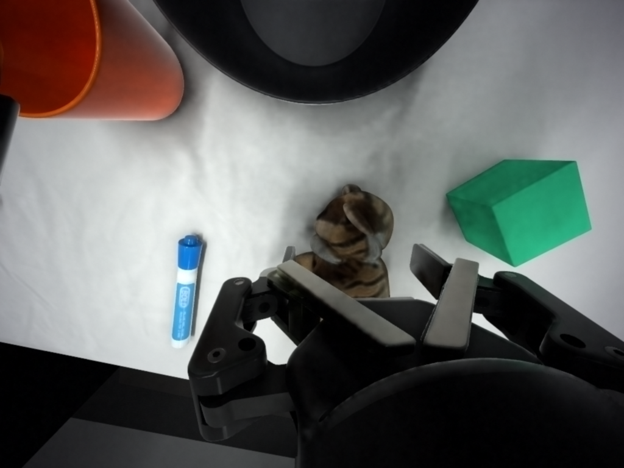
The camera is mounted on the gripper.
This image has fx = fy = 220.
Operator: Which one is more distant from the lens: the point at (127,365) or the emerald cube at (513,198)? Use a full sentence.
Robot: Between the emerald cube at (513,198) and the point at (127,365), the one that lies farther from the camera is the point at (127,365).
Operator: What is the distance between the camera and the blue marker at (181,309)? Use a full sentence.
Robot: Seen from the camera, the blue marker at (181,309) lies at a depth of 21.0 cm.
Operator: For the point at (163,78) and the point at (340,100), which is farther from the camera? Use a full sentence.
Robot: Seen from the camera, of the point at (163,78) and the point at (340,100) the further one is the point at (163,78).
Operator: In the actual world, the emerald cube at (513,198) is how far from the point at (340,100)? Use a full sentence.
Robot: The 3D distance between the emerald cube at (513,198) and the point at (340,100) comes to 12.7 cm.
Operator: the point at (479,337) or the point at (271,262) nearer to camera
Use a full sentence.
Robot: Of the two, the point at (479,337) and the point at (271,262), the one nearest the camera is the point at (479,337).
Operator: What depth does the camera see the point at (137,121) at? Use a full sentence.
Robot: By my estimate, the point at (137,121) is 17.2 cm from the camera.
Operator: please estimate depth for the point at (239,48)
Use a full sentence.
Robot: From the lens, the point at (239,48) is about 14.2 cm away.
